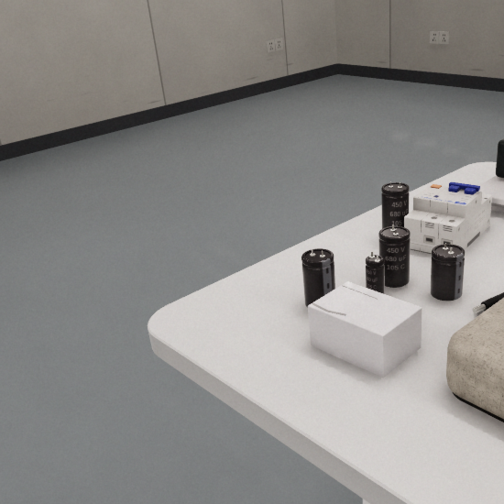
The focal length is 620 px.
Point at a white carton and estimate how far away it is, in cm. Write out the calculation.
Location: (367, 318)
Edges: (307, 309), (419, 348)
Span in pixels = √((419 − 307)² + (348 − 309)²) = 119 px
Actual span ≈ 9.8 cm
Depth = focal length × actual span / span in pixels = 620 × 9.8 / 119 = 51.1 cm
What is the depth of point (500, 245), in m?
0.68
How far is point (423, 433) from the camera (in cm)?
43.4
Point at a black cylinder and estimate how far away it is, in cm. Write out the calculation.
Location: (453, 268)
Edges: (445, 301), (448, 243)
Span in pixels = √((448 − 445)² + (301 − 243)²) = 58 px
Actual span ≈ 5.4 cm
Depth = focal length × actual span / span in pixels = 620 × 5.4 / 58 = 57.7 cm
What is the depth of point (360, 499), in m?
1.31
